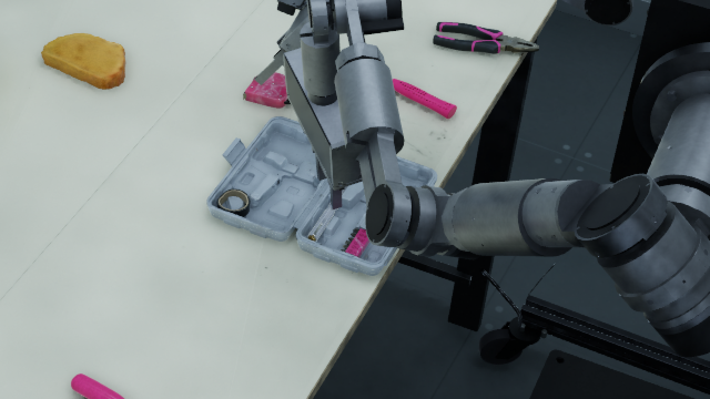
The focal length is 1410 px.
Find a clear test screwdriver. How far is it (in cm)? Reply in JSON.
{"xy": [316, 228], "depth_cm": 177.4}
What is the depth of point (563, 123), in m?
3.07
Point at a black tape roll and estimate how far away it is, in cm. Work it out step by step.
Position in the image: (245, 198)
Edges: (219, 196), (249, 206)
Span in the image = sqrt((249 - 219)^2 + (206 - 196)^2) = 32 px
Actual span ≈ 4.2 cm
Distance = focal length * actual span / span in the image = 1410 * 4.2 / 32 = 185.1 cm
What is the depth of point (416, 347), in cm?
260.5
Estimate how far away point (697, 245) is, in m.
1.08
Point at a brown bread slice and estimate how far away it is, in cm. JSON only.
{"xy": [97, 67], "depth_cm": 197.8}
